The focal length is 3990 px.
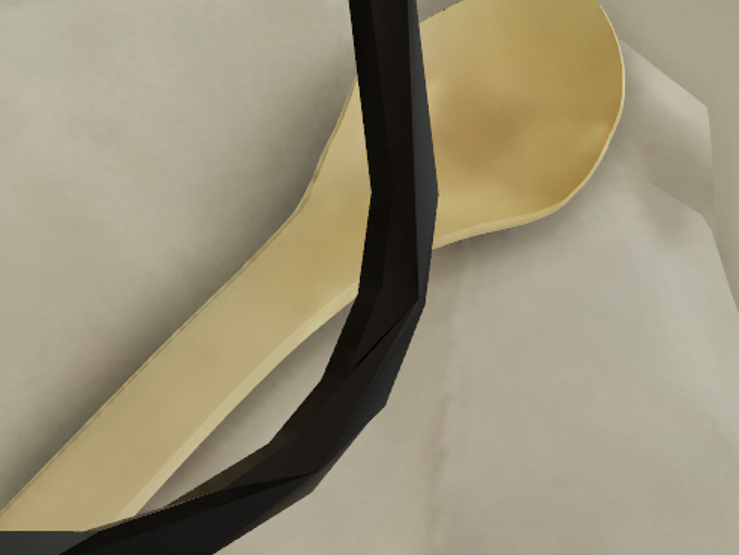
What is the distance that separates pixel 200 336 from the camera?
19.81 inches

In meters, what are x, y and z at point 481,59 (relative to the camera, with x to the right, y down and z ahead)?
(0.015, -0.030, 0.548)

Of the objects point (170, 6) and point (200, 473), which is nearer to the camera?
point (200, 473)

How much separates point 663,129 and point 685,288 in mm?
29

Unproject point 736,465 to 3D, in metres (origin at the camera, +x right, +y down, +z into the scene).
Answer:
(0.048, 0.024, 0.520)

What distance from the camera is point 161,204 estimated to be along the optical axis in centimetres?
52.5

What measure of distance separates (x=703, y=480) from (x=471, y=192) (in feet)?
0.166

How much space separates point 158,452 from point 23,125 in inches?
2.29

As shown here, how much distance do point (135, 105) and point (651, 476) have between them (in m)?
0.085

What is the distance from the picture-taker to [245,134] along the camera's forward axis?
1.758ft

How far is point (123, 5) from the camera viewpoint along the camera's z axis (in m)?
0.544

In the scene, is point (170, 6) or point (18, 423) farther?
point (170, 6)

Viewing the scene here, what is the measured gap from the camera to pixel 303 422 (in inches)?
11.72

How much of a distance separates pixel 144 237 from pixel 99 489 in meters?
0.046

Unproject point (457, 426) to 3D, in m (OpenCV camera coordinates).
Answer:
(0.011, 0.019, 0.514)

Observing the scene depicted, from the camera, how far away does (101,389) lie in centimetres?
50.6

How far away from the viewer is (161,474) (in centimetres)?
49.2

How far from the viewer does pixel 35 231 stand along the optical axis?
1.701ft

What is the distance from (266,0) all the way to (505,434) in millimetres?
76

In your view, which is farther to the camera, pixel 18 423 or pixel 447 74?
pixel 447 74

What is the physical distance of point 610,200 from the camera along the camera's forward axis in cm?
54.3
